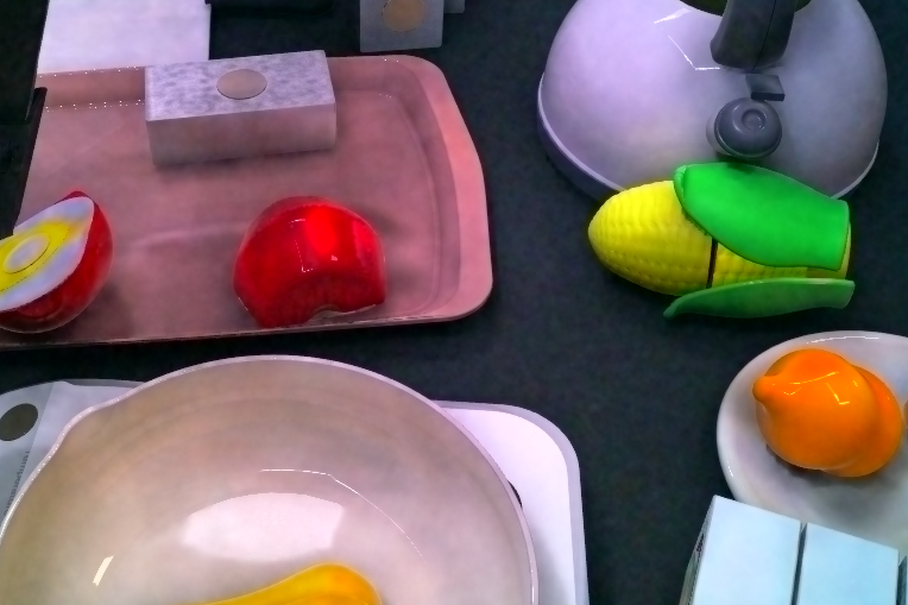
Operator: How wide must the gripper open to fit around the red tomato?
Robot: The true width of the red tomato is 2.0 inches.
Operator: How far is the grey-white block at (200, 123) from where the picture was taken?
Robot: From the viewpoint of this photo, the grey-white block at (200, 123) is 16.7 inches away.
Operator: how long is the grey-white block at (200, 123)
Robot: The length of the grey-white block at (200, 123) is about 2.8 inches.
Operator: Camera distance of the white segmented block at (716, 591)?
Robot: Looking through the camera, the white segmented block at (716, 591) is about 10.4 inches away.
